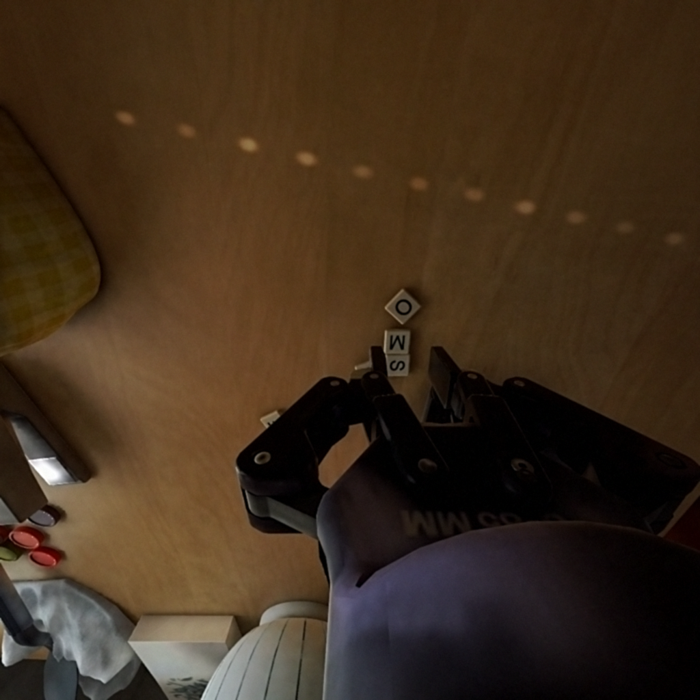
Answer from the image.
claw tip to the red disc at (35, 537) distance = 44.6 cm
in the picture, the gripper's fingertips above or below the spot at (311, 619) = above
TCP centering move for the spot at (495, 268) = 6.3 cm to the right; 5.2 cm up
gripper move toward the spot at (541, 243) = 8.9 cm to the right; 6.7 cm up; 3.4 cm forward
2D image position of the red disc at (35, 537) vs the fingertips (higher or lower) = lower
